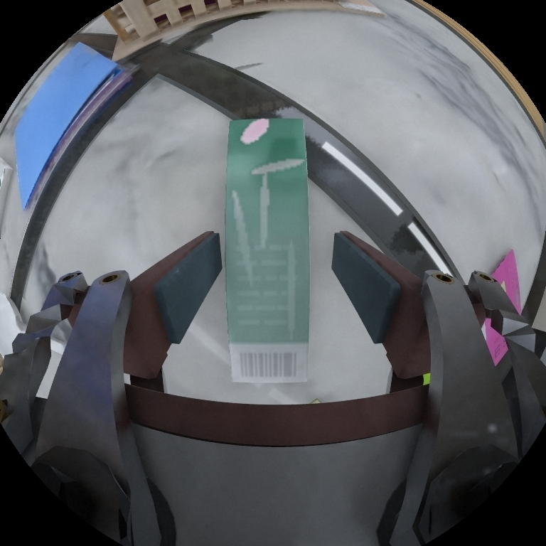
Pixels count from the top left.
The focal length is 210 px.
[request] The green white tablet box at (271, 242): more than 6.1 centimetres from the lens or not?
[reply] Yes.
[request] Identify whichever of the spot at (178, 74) and the spot at (62, 380) lies farther from the camera.
[reply] I think the spot at (178, 74).
[request] I want to know how far the spot at (280, 108) is from the green white tablet box at (271, 242).
[reply] Approximately 13.0 centimetres.
[request] Say which is more distant from the camera: the spot at (252, 333) or the spot at (355, 158).
[reply] The more distant is the spot at (355, 158).
[request] please estimate depth for the spot at (280, 108)
[reply] It's about 13.9 centimetres away.
[request] What is the depth value of the spot at (307, 320)?
[reply] Roughly 9.3 centimetres.
[request] In this picture, how far from the camera is the spot at (398, 292)?
[reply] Depth: 4.8 centimetres.
